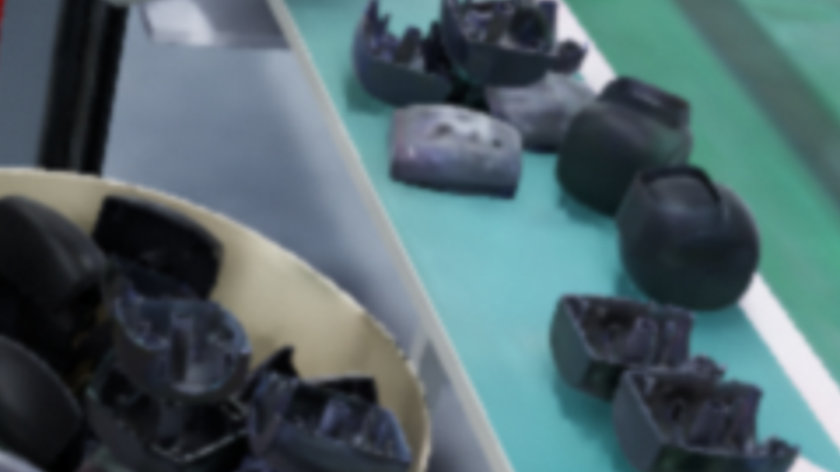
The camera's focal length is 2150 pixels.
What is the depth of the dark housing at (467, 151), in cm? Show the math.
Real size ≈ 12.6 cm
Edge pixels: (385, 144), (520, 156)
Size in pixels = √((520 - 385)² + (156 - 144)²) = 136 px
Depth = focal length × real size / size in pixels = 2150 × 12.6 / 136 = 199.2 cm
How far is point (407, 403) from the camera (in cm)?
188.9
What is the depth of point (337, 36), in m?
2.238
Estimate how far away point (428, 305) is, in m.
1.838
